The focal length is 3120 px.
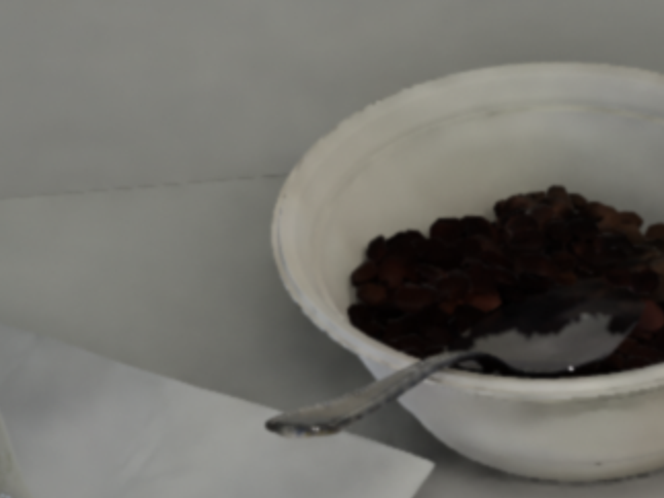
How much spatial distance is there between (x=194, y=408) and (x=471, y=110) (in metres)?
0.131

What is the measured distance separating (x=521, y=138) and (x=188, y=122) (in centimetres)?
11.2

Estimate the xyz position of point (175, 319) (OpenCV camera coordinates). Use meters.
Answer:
(-0.046, 0.021, 0.915)

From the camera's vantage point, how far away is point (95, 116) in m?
0.959

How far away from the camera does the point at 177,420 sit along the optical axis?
0.840 m

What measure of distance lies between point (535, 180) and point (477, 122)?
0.084ft

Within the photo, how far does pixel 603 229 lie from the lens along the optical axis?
2.926 ft

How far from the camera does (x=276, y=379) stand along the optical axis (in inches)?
34.96

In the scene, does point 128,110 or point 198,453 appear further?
point 128,110

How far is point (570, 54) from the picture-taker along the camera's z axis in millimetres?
955

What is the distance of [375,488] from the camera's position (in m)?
0.808

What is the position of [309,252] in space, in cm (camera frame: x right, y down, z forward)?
(-0.6, 0.1, 85.2)

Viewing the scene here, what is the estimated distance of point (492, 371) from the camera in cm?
81.8

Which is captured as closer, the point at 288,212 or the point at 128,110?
the point at 288,212

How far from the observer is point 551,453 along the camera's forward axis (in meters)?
0.819

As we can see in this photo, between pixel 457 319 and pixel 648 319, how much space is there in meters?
0.052
